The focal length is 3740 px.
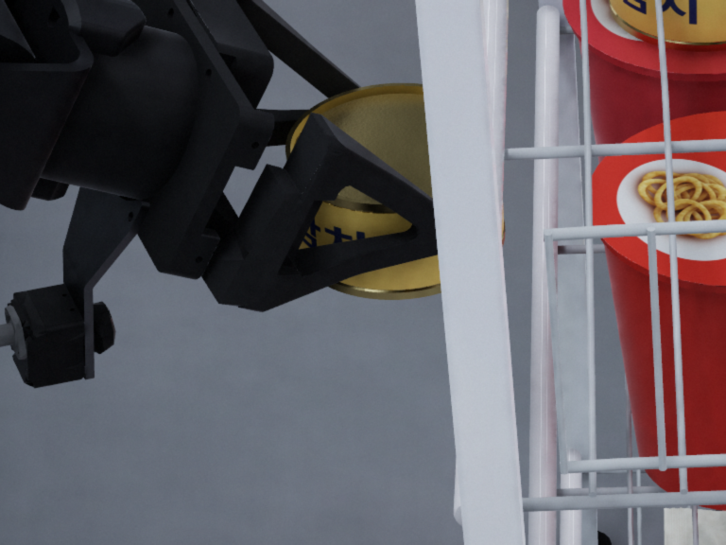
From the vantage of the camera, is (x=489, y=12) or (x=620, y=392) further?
(x=620, y=392)

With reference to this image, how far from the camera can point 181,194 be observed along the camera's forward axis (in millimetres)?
1221

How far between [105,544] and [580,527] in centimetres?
27.0

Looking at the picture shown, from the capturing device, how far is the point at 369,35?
226.8 cm

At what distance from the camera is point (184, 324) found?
204.7cm

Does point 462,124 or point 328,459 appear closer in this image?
point 462,124

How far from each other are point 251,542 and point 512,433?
3.177ft

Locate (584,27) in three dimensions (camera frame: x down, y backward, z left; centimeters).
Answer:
(-7.6, -116.1, -6.9)

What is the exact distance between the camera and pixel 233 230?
48.51 inches

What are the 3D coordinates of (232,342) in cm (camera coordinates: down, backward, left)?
(3.8, -202.9, 7.1)

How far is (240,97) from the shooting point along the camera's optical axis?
120.5 centimetres

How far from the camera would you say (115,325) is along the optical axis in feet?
6.726

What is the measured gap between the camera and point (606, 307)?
2.029 metres

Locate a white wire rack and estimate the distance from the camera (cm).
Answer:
(472, 168), 88.6 cm

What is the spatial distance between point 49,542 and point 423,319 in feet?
0.842

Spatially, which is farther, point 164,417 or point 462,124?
point 164,417

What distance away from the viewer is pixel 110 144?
47.71 inches

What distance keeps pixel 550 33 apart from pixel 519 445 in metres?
0.355
